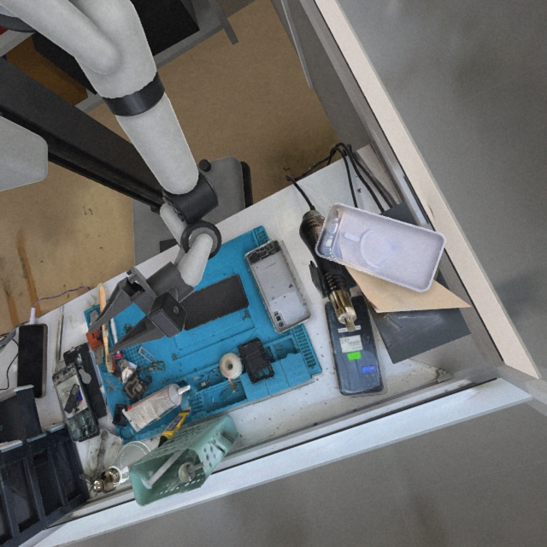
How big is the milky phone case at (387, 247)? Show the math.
Real size ≈ 15.2 cm
Edge pixels: (323, 224), (437, 265)
Apparent size = √((437 − 323)² + (265 − 224)²) = 121 px
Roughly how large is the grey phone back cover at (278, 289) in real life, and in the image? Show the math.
Real size ≈ 16.8 cm
Edge pixels: (259, 246), (295, 326)
Apparent size = √((295 − 259)² + (326 − 246)²) = 88 px
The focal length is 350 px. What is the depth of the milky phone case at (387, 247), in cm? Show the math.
Distance = focal length × real size / apparent size = 350 × 15.2 / 121 = 44.0 cm
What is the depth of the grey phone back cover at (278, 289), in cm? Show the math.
Distance = focal length × real size / apparent size = 350 × 16.8 / 88 = 66.8 cm
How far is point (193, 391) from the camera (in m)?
0.70
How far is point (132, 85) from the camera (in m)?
0.34
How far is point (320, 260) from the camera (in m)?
0.51
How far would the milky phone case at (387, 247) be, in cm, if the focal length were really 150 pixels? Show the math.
Distance = focal length × real size / apparent size = 150 × 15.2 / 121 = 18.8 cm
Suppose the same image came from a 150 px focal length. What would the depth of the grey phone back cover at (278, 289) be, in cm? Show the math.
Distance = focal length × real size / apparent size = 150 × 16.8 / 88 = 28.6 cm
